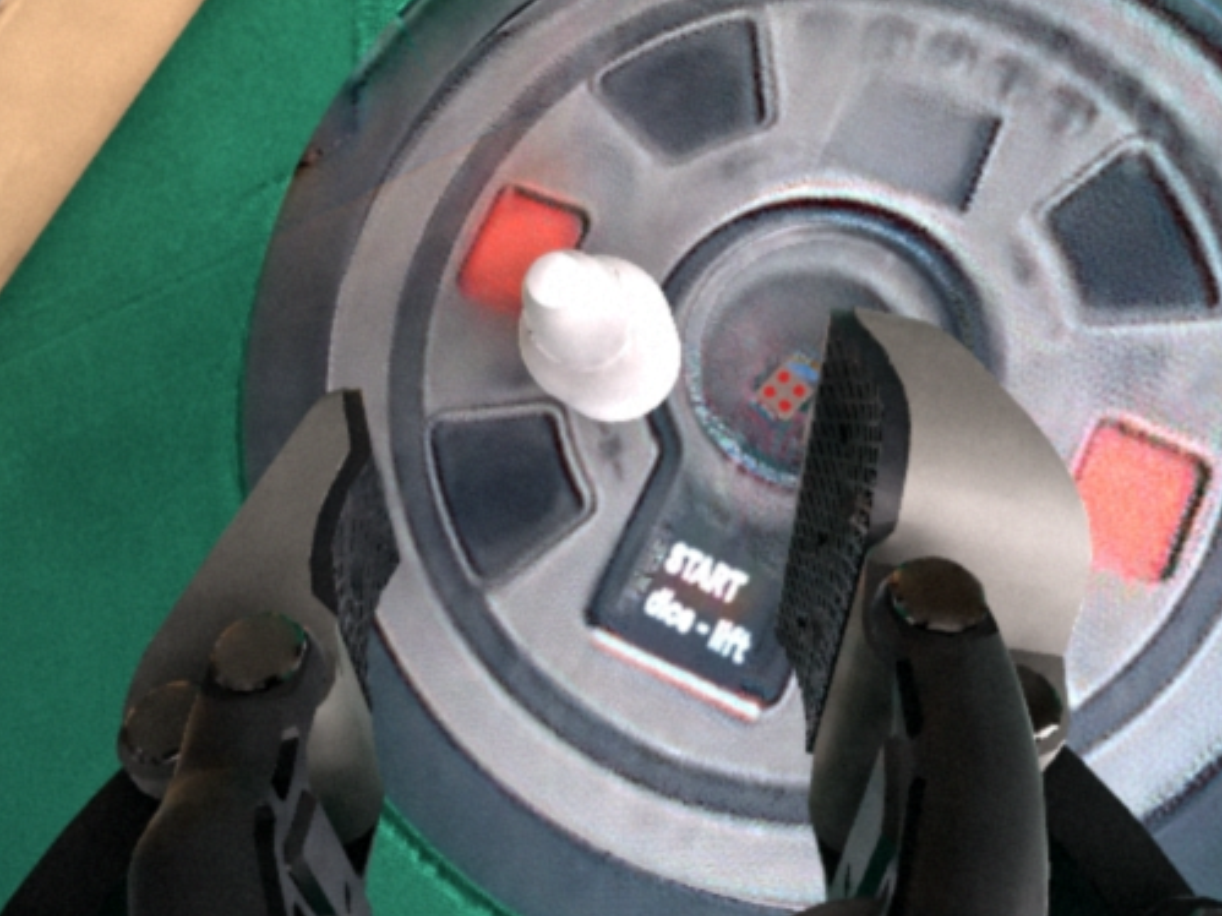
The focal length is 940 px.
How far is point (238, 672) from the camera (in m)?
0.081
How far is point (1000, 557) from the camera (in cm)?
8.7
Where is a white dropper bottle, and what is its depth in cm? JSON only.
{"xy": [576, 341], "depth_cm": 13.5}
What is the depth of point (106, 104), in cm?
21.2
